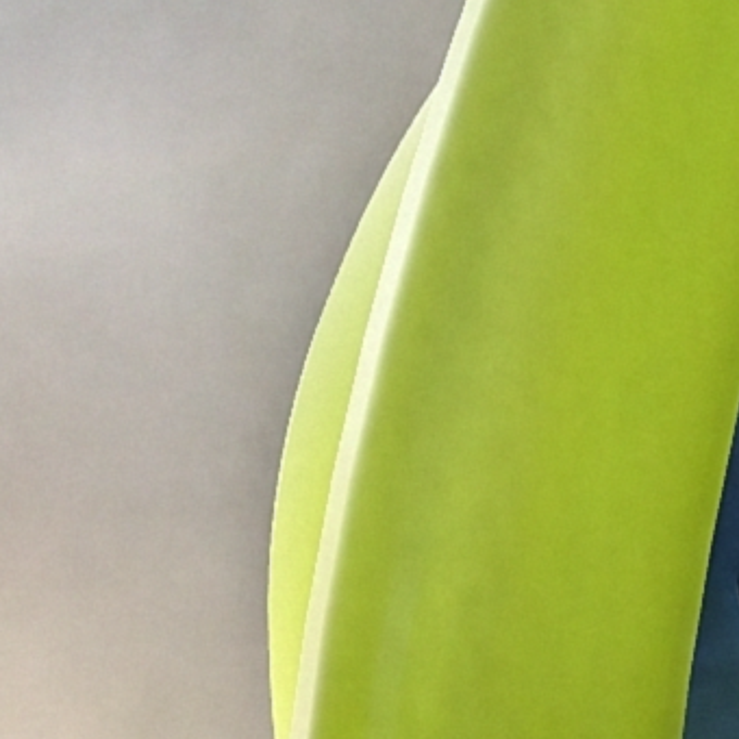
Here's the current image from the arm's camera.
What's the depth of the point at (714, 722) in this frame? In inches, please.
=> 8.2 inches
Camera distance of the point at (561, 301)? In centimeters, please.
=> 6.1 centimeters
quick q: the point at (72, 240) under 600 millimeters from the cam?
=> yes
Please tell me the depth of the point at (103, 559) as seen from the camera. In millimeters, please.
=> 238 millimeters
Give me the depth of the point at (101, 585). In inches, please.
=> 9.4 inches
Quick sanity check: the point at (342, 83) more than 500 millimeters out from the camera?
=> no
